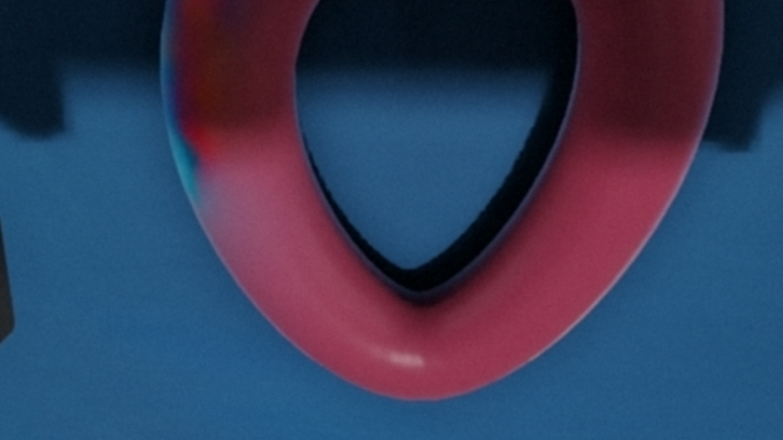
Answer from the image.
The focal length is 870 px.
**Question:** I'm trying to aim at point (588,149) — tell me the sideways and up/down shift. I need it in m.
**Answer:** Right by 0.017 m; up by 0.007 m.

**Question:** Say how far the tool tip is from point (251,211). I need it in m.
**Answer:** 0.032 m.

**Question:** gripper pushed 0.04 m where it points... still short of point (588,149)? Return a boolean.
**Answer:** False

